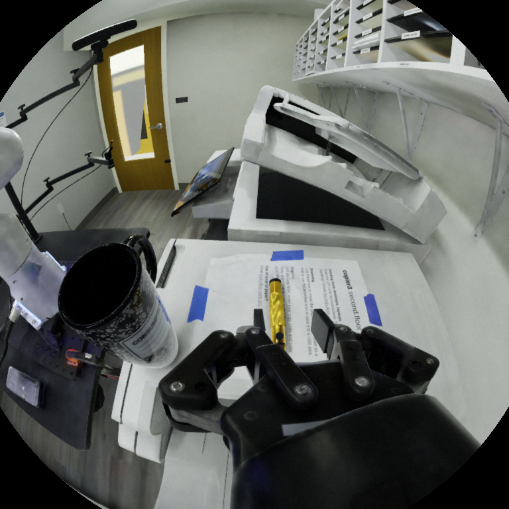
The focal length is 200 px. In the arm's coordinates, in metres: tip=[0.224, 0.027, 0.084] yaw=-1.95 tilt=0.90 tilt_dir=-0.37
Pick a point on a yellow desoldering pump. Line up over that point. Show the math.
Yellow desoldering pump: pixel (274, 287)
Going straight down, the gripper lands at: (272, 353)
Gap right in the picture: about 0.004 m
Gap up in the picture: about 0.095 m
Picture right, in the arm's axes = (cos(yaw), sin(yaw)) = (cos(-1.95), sin(-1.95)) = (-0.370, -0.929)
Picture up, in the arm's axes = (-sin(yaw), cos(yaw)) = (0.929, -0.370)
Move = gap right * picture right + gap up * picture up = 0.004 * (-0.370, -0.929) + 0.095 * (0.929, -0.370) = (0.087, -0.039) m
Target = tip + move = (0.224, 0.027) + (0.087, -0.039) = (0.311, -0.012) m
Distance to move = sqrt(0.087^2 + (-0.039)^2) = 0.095 m
Already lined up (within 0.02 m)? 0.095 >= 0.02, so no
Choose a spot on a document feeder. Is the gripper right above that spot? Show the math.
Document feeder: pixel (411, 207)
Going straight down, the gripper lands at: (272, 353)
Gap right in the picture: about 0.317 m
Gap up in the picture: about 0.240 m
Picture right, in the arm's axes = (cos(yaw), sin(yaw)) = (cos(-1.95), sin(-1.95)) = (-0.370, -0.929)
Picture up, in the arm's axes = (-sin(yaw), cos(yaw)) = (0.929, -0.370)
Move = gap right * picture right + gap up * picture up = 0.317 * (-0.370, -0.929) + 0.240 * (0.929, -0.370) = (0.106, -0.383) m
Target = tip + move = (0.224, 0.027) + (0.106, -0.383) = (0.330, -0.356) m
Distance to move = sqrt(0.106^2 + (-0.383)^2) = 0.397 m
Lined up (within 0.02 m)? 0.397 >= 0.02, so no
